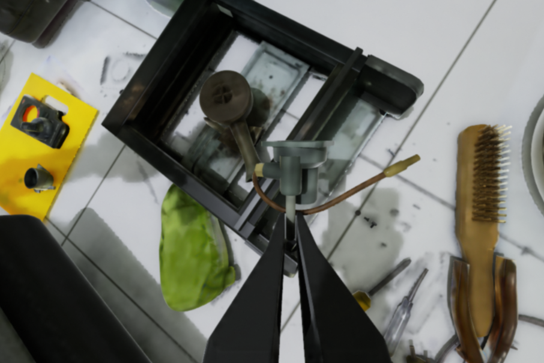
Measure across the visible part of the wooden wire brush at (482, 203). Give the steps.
Physical span ~ 25.8 cm
Edge pixels: (478, 337), (485, 124)
Span in pixels = sqrt((485 - 478)**2 + (337 - 124)**2) = 213 px
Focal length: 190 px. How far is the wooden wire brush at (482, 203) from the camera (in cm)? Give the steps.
Depth = focal length * physical span / span in pixels = 190 * 25.8 / 213 = 23.0 cm
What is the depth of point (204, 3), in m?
0.263
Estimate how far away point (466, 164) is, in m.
0.245
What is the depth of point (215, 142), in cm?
30.6
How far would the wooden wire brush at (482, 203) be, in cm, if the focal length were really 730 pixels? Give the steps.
Depth = focal length * physical span / span in pixels = 730 * 25.8 / 213 = 88.4 cm
